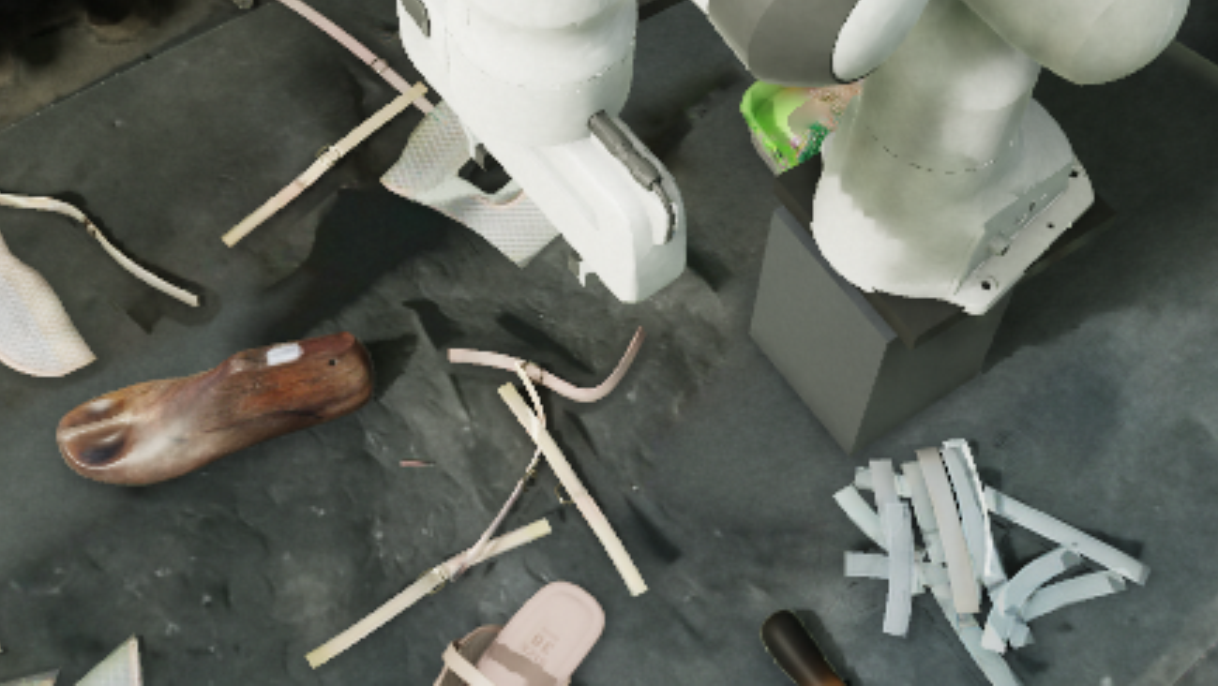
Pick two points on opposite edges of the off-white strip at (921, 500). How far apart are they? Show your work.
Real size ≈ 8.5 cm
Edges: (911, 464), (939, 563)
Apparent size = √((939 − 911)² + (563 − 464)²) = 103 px
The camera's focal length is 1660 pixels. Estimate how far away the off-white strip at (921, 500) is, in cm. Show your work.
Depth = focal length × real size / apparent size = 1660 × 8.5 / 103 = 137.0 cm
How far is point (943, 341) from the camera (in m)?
1.295
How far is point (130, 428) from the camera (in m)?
1.320
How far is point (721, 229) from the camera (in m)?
1.498
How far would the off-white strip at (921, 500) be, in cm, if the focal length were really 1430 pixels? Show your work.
Depth = focal length × real size / apparent size = 1430 × 8.5 / 103 = 118.0 cm
